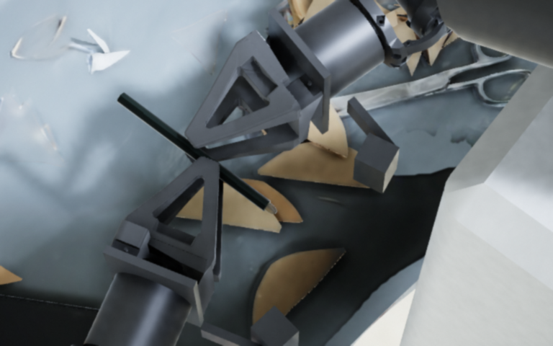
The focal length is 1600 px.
**Question:** Give me the depth of the dark pencil seen at (149, 118). Give it in feet.
**Answer:** 3.7

**Question:** How far into the scene is the white scrap seen at (98, 63), counting from the camera, in feet?
**Answer:** 4.3

**Question:** Can you estimate how far the metal scissors seen at (424, 88) is from the dark pencil seen at (149, 118), in feet?
**Answer:** 0.9

**Question:** Camera distance of the point at (20, 187), in feet?
**Answer:** 4.2

